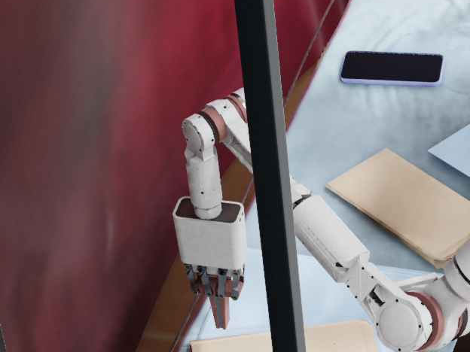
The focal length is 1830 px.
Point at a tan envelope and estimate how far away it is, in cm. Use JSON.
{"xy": [428, 205], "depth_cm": 267.2}
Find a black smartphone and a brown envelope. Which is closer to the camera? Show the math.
Black smartphone: at (376, 74), depth ~ 293.5 cm
Brown envelope: at (435, 263), depth ~ 259.4 cm
Comparison: 259.4 < 293.5
Closer to the camera: brown envelope
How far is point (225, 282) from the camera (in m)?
2.40
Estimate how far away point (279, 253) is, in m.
1.66
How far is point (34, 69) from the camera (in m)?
2.55
